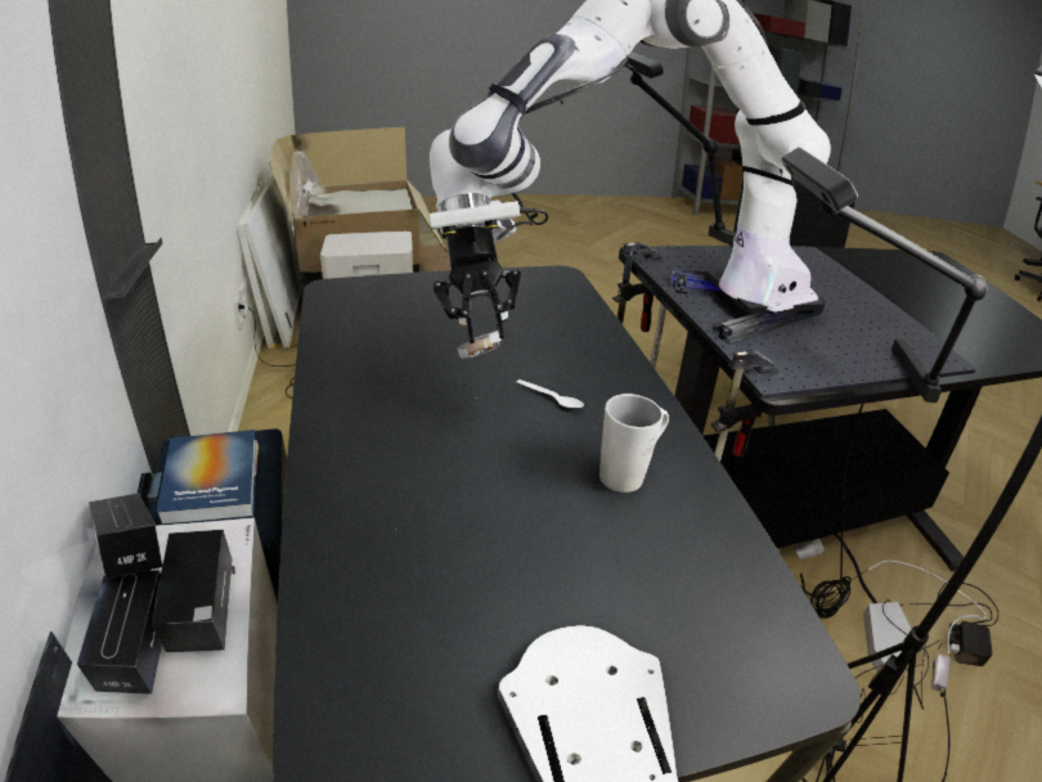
[request] What's the end-to-end length of the white mug seen at column 629, row 449 (millimeters)? Just the number.
[reply] 144
[request] What's the camera's distance to the silver metal mounting plate (millimeters)? Just the number.
[reply] 698
[request] Need depth of the black box seen at column 188, row 620 from the camera. (in millimeters) Just the number.
[reply] 934
